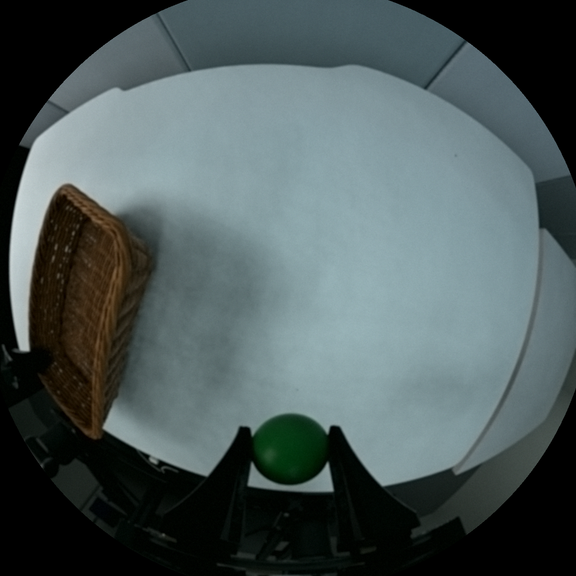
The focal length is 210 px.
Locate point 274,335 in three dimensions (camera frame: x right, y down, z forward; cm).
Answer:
(-1.4, 5.1, 21.9)

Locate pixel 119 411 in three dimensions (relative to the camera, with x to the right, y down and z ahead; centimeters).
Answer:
(-30.1, 22.0, 24.3)

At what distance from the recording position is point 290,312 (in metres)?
0.215

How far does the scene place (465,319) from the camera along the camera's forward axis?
0.215 meters

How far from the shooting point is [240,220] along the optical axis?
20.4cm

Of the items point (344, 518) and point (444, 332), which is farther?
point (444, 332)

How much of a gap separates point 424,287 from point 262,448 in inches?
9.06

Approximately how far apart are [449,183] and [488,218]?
9.2cm

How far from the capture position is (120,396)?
238 millimetres

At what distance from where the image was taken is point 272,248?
20.8 centimetres

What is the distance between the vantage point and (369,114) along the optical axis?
0.605ft

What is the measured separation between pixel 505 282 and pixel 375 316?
0.838 ft

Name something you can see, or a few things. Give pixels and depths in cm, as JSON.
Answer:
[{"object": "brown wicker basket", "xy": [130, 254], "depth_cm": 13.2}, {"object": "green ball", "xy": [298, 449], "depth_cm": 7.4}]

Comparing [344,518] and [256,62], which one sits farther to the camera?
[256,62]

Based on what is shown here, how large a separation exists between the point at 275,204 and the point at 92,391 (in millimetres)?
374

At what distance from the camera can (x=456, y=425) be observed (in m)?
0.241

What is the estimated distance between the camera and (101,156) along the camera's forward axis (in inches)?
7.47

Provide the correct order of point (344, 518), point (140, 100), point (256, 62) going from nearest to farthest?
point (344, 518) < point (140, 100) < point (256, 62)
